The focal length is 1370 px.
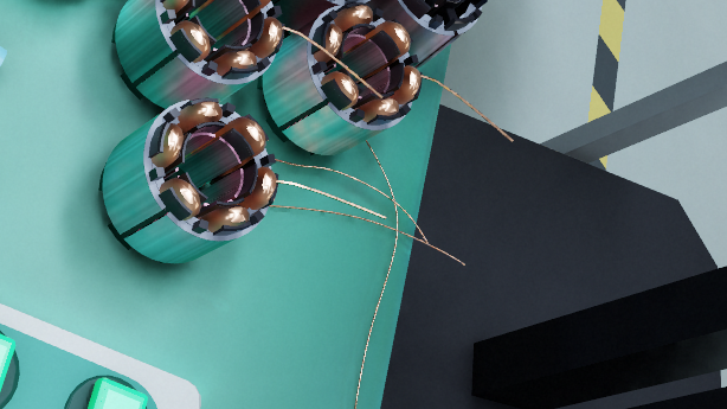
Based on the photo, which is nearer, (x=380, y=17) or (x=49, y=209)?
(x=49, y=209)

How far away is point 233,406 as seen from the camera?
0.364 meters

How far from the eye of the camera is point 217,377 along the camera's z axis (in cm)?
36.3

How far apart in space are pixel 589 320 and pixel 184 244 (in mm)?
852

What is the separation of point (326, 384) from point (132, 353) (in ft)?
0.197

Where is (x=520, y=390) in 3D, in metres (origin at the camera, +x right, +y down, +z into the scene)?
(0.141, 0.167, 1.232)

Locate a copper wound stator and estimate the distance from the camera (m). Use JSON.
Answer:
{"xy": [220, 147], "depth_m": 0.353}

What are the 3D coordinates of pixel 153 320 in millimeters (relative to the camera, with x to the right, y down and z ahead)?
(-55, 30, 357)

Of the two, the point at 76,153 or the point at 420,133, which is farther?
the point at 420,133

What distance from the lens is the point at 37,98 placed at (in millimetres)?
355

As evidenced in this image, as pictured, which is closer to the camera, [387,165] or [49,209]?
[49,209]

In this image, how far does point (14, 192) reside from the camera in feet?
1.127

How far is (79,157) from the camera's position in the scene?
1.172ft

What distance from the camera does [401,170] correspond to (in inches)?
16.62

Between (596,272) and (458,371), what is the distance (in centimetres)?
22.4

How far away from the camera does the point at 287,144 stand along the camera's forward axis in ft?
1.308

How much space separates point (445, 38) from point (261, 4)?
0.229 feet

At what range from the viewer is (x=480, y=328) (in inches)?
50.71
